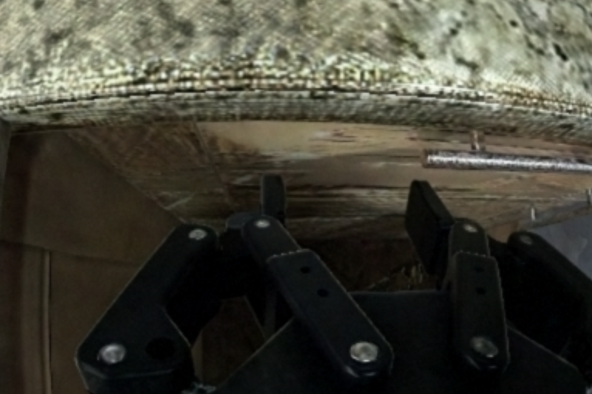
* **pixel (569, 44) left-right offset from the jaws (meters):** right: 0.11
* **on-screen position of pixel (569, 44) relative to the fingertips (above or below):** above
